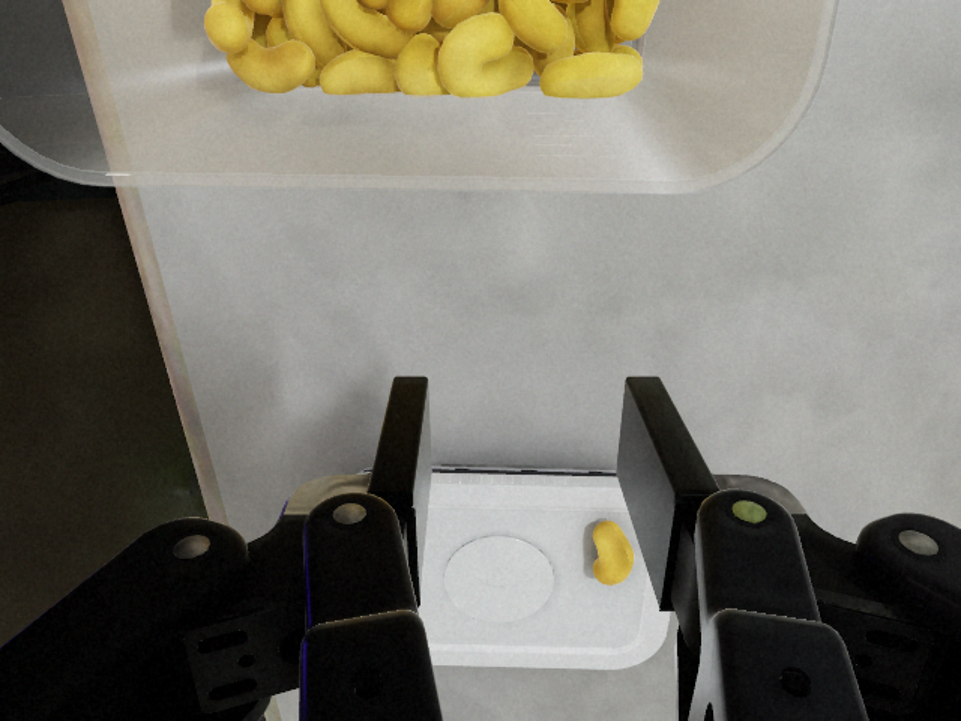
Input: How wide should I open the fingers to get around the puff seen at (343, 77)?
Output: The width of the puff seen at (343, 77) is 13 mm.
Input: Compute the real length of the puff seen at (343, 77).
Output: Along its longest axis, the puff seen at (343, 77) measures 24 mm.
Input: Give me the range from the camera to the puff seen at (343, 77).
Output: The distance between the lens and the puff seen at (343, 77) is 231 mm.
